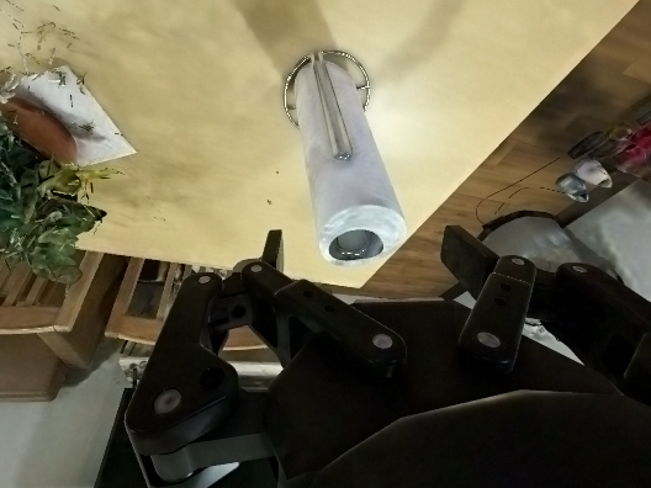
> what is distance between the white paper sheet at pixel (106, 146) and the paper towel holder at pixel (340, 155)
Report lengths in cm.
43.2 cm
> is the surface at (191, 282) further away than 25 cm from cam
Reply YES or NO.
NO
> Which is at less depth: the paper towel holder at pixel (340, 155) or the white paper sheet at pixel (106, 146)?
The paper towel holder
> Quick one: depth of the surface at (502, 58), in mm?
407 mm
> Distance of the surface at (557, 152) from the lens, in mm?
1521 mm
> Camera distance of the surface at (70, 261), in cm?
43.7 cm
